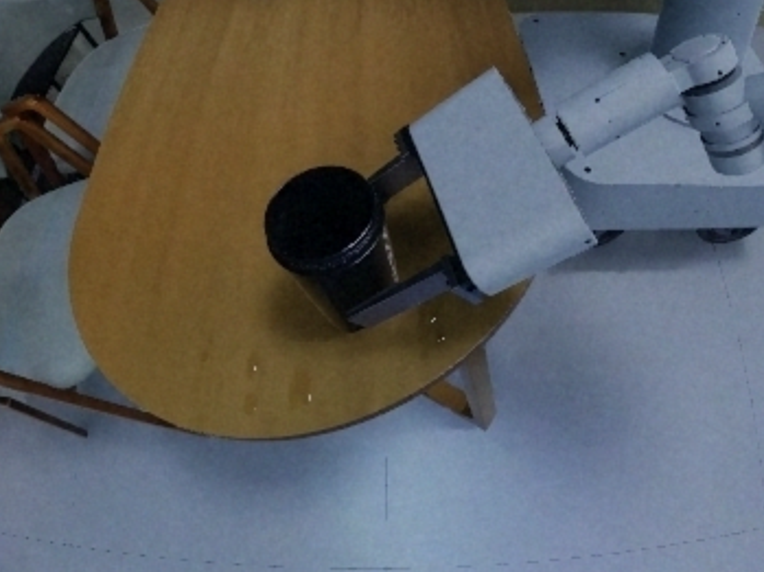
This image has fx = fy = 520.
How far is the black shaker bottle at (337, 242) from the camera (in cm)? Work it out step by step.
Physical size: about 8.3 cm
Edges: (295, 281), (382, 203)
Size in the image = sqrt((382 - 295)^2 + (281 - 203)^2) = 117 px
Distance from the camera = focal length * physical size / size in the image = 520 * 8.3 / 117 = 36.9 cm
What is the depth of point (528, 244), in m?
0.302
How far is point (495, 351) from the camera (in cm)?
105.0
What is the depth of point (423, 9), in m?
0.608
